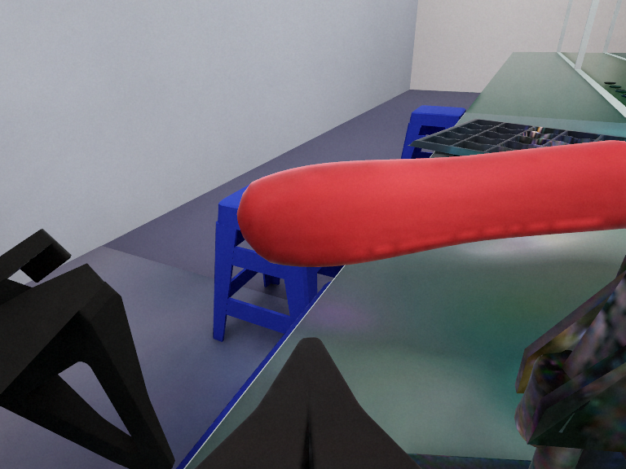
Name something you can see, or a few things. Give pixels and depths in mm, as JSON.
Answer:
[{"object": "red-handled hand press", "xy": [309, 228], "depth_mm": 65}]

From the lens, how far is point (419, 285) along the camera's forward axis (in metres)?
0.359

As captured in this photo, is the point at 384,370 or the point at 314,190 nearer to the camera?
the point at 314,190

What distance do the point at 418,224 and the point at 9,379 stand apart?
112mm

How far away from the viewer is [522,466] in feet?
0.658

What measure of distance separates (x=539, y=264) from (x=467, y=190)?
38.1cm

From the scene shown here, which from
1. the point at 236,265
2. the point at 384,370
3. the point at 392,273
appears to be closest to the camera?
the point at 384,370

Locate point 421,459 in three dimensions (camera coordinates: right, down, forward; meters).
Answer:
(0.055, 0.115, 0.204)

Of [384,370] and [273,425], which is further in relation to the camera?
[384,370]

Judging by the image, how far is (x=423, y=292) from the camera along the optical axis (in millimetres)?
349

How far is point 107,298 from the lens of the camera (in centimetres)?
14.3

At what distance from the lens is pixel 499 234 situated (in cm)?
6.7

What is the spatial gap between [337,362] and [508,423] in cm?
10.9

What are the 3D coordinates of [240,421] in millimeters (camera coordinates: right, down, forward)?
(-43, 110, 236)

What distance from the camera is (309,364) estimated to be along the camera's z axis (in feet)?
0.239

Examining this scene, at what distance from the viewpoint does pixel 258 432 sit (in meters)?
0.050

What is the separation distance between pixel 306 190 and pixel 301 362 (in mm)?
32

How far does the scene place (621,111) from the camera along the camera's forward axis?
108.0 cm
